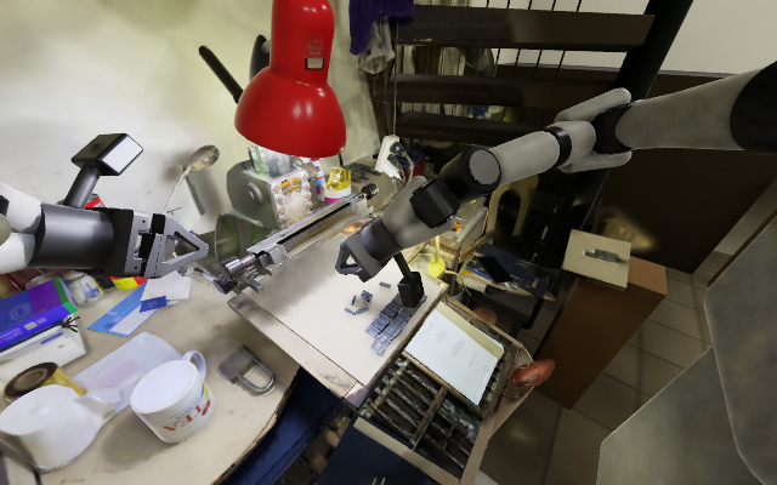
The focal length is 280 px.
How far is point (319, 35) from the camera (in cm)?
24.6
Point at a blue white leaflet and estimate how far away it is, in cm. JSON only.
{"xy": [123, 315], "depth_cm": 65.6}
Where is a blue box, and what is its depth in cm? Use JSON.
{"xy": [51, 302], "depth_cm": 55.7}
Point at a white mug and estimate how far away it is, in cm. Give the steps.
Position in the image: (185, 412)
Edges: (159, 366), (193, 435)
Apparent span = √((193 - 159)² + (435 - 366)²) = 77 px
Real span ≈ 12.6 cm
Depth = focal length × real span / apparent span = 280 × 12.6 / 77 = 45.8 cm
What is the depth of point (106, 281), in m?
0.715
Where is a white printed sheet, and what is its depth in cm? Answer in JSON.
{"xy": [432, 349], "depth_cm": 85.1}
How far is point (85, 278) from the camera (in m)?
0.667
